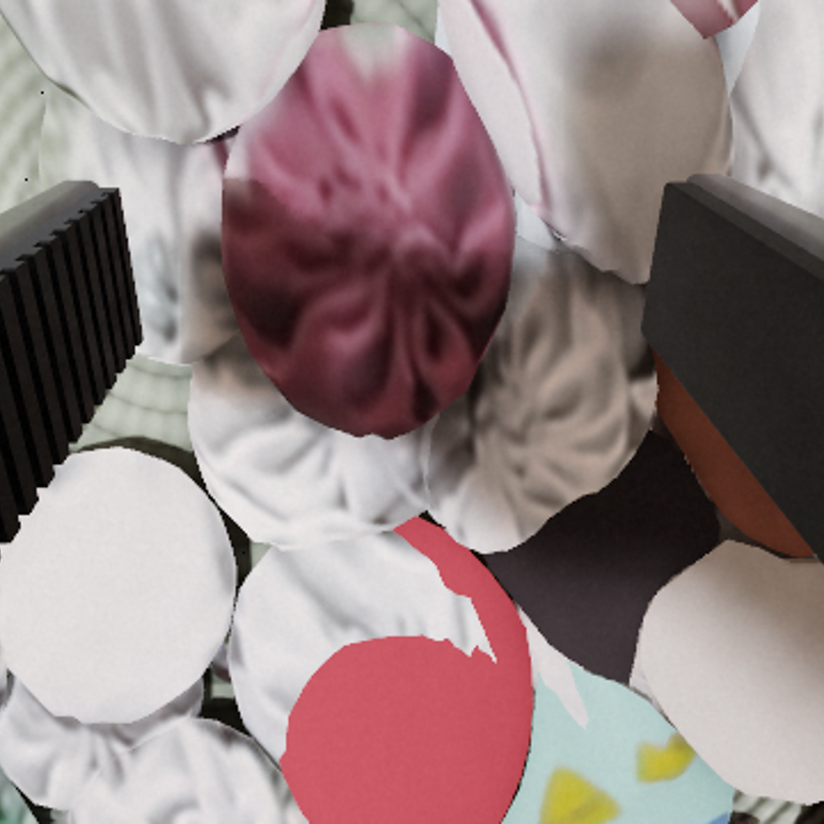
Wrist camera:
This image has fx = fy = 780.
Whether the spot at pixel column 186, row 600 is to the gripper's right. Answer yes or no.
No.
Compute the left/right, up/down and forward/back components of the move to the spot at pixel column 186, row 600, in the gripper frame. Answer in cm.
Left by 4.0 centimeters, down by 7.7 centimeters, forward by 1.3 centimeters.
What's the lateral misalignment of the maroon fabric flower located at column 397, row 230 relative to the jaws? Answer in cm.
Right by 0.2 centimeters.
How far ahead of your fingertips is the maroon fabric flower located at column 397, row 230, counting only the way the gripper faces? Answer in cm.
~2.9 centimeters.
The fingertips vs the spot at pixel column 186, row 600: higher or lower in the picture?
Higher.
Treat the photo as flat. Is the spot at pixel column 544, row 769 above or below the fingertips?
Below.
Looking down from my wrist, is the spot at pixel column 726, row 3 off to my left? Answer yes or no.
No.
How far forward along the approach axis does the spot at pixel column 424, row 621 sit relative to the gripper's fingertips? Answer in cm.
~1.2 centimeters.
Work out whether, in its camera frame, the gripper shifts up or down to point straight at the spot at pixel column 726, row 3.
Up.
